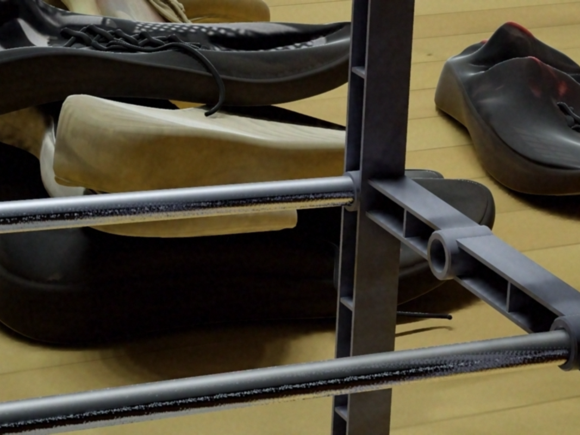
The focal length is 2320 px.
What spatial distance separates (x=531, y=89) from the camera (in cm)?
146.0

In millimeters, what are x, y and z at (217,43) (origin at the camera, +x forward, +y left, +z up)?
(1262, 39, 95)

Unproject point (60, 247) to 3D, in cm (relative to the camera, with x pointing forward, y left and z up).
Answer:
(114.4, 11.3, -1.5)

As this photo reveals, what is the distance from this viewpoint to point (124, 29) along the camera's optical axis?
125.2 centimetres

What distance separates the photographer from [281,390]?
1.972 ft

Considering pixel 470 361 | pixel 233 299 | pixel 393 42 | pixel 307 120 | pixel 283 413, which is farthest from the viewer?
pixel 307 120

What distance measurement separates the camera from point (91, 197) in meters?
0.721

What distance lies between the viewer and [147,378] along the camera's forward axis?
1106 mm

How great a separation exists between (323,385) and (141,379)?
0.507 meters

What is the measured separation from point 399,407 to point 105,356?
0.150 metres

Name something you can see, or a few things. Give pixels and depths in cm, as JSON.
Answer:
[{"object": "grey metal shoe rack", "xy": [376, 139], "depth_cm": 75.0}]

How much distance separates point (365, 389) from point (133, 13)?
920 mm

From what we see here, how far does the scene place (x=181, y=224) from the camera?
110.7 cm

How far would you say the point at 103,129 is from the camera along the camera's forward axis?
42.47 inches

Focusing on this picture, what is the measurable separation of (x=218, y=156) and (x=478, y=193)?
0.197 metres

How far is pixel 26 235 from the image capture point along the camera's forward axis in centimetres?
115.2

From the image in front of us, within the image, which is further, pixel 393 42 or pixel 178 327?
pixel 178 327
